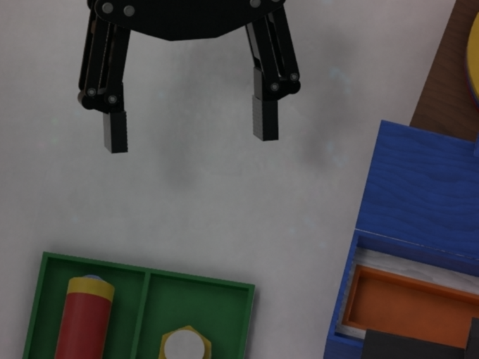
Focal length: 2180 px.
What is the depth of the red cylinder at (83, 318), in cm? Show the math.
True size ≈ 2.3 cm
Edges: (62, 314), (108, 323)
Size in the image = sqrt((108 - 62)^2 + (323 - 314)^2) = 47 px
Distance from the camera = focal length * true size / size in the image = 2180 * 2.3 / 47 = 106.7 cm
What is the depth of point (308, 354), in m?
1.08
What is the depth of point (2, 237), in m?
1.11
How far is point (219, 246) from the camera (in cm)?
110.5
